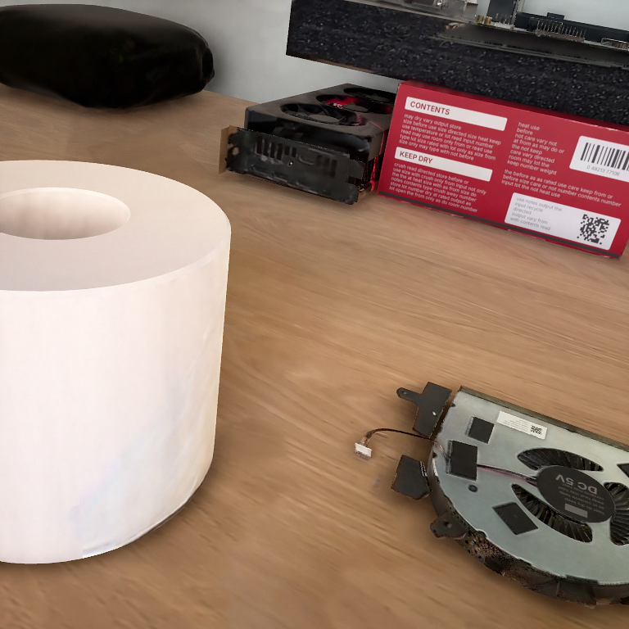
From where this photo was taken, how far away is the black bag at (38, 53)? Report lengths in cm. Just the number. 64.7
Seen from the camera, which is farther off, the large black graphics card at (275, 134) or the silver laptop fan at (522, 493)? large black graphics card
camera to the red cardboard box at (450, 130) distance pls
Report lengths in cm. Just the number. 51.9
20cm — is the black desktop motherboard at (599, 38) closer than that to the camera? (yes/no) No.
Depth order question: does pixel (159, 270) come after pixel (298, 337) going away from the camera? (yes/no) No.
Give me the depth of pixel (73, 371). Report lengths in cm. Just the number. 15.7
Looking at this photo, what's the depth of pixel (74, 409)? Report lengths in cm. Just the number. 16.3
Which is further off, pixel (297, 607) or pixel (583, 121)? pixel (583, 121)
